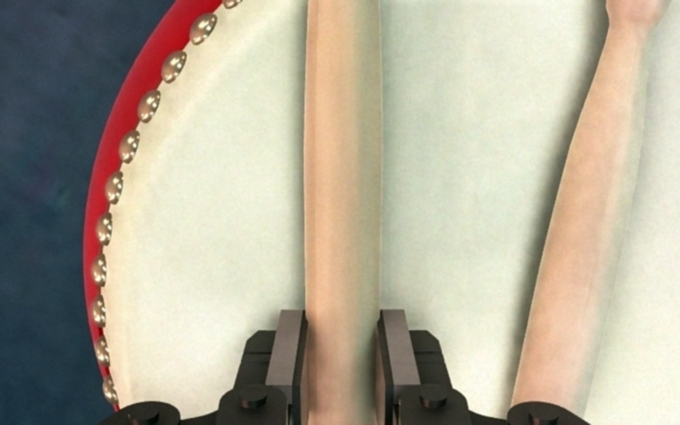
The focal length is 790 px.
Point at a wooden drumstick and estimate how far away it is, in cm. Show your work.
Location: (583, 273)
Edges: (557, 196), (630, 211)
Size in the image = sqrt((630 - 557)**2 + (211 - 196)**2) = 75 px
True size ~ 1.5 cm
Distance from the camera = focal length * true size / size in the image = 790 * 1.5 / 75 = 15.8 cm
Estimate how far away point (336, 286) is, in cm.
16.5
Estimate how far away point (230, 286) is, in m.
0.184
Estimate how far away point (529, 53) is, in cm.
16.8
